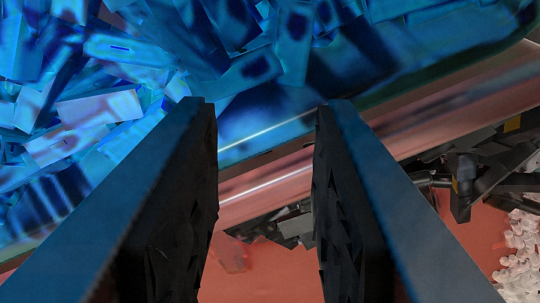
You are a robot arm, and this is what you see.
Input: By how much, and which way, is the spot at x=85, y=69 off to the side of the gripper in metres?
Output: left 0.058 m
Input: displacement to the spot at x=431, y=28, fingertip origin, gripper axes
[metres]
Output: right 0.045 m, up 0.021 m and forward 0.041 m
Input: If the gripper were to line up with the spot at x=395, y=116, would it shift left or right?
Output: right
